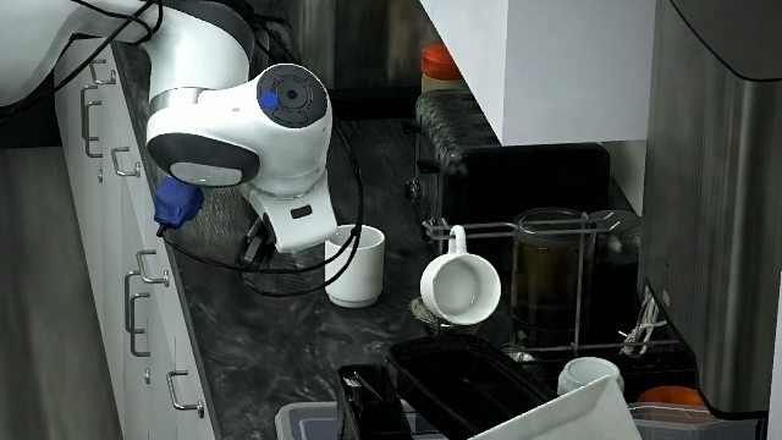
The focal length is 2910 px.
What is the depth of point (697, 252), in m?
2.910
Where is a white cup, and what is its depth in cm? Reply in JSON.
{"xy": [450, 290], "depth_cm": 329.8}
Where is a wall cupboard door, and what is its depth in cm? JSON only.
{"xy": [479, 33], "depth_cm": 328.0}
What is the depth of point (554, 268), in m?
3.591
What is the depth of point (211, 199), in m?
4.181
